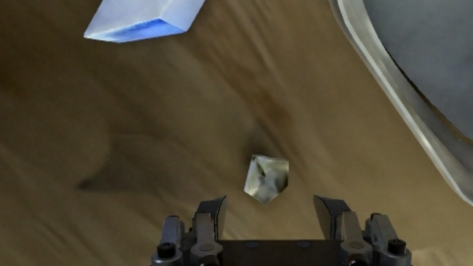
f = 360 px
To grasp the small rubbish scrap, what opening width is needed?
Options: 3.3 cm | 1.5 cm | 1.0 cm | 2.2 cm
3.3 cm

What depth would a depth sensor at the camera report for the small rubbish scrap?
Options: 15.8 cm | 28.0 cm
28.0 cm

